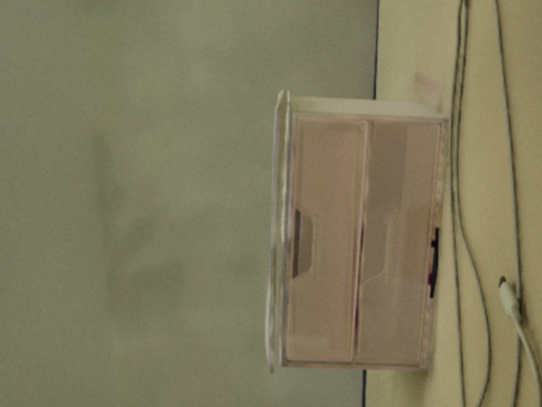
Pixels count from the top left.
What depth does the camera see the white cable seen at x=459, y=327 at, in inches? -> 22.7 in.
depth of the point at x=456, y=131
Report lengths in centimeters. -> 61.1 cm.
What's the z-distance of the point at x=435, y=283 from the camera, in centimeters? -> 67.5 cm.
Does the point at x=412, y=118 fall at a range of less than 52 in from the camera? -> Yes.
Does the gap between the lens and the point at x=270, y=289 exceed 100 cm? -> No.
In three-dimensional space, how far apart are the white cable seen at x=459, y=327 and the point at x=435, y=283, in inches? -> 4.0 in.
